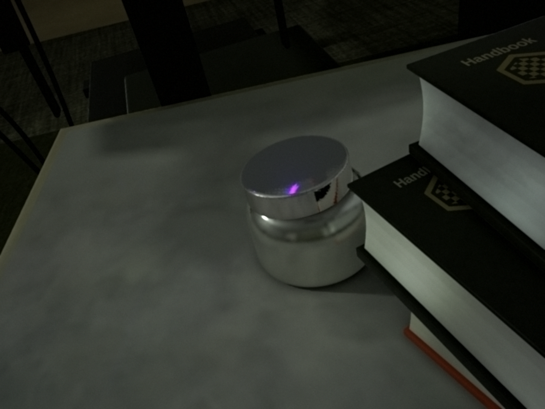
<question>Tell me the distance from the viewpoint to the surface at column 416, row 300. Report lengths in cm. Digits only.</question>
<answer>21.8</answer>
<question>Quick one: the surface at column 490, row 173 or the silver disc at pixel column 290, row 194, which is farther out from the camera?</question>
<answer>silver disc at pixel column 290, row 194</answer>
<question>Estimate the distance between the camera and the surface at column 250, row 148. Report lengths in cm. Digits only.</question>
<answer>42.0</answer>
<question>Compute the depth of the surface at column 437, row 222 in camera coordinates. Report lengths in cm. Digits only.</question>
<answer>19.4</answer>
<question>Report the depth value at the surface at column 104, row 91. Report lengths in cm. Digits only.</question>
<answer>118.7</answer>
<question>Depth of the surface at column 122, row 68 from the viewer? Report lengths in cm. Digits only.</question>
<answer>127.8</answer>
